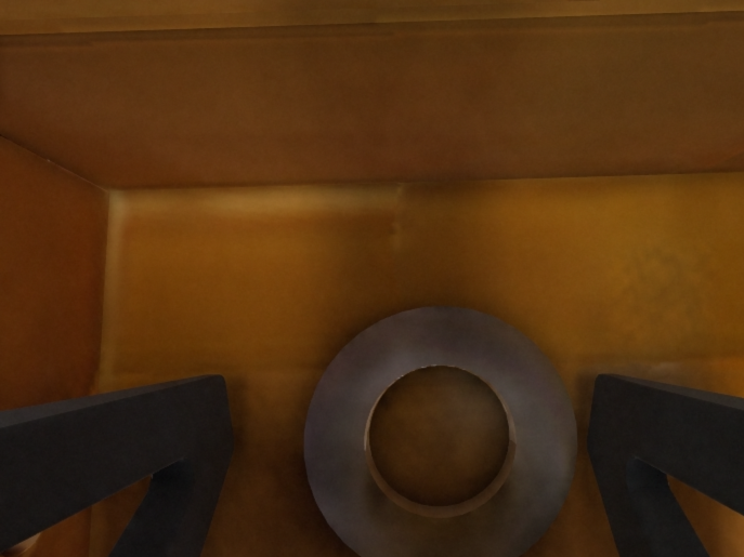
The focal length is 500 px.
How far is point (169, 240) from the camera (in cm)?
9.3
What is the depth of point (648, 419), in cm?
6.2
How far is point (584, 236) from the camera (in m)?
0.093
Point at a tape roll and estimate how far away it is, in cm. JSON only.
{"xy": [536, 403], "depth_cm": 8.3}
